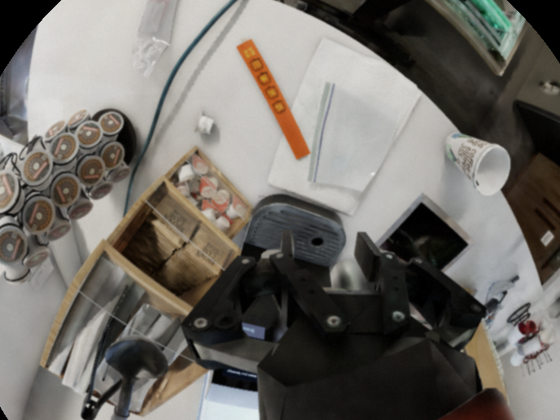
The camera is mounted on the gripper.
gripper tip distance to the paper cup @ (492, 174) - 37.1 centimeters
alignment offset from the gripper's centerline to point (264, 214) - left 6.7 centimeters / down 5.9 centimeters
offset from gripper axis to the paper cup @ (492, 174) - right 33.8 centimeters / up 6.7 centimeters
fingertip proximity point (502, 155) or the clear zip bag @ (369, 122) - the clear zip bag @ (369, 122)
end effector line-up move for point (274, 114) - left 4.6 centimeters / up 12.0 centimeters
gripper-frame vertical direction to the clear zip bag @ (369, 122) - up
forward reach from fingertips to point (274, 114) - 22.8 centimeters
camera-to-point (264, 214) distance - 41.6 centimeters
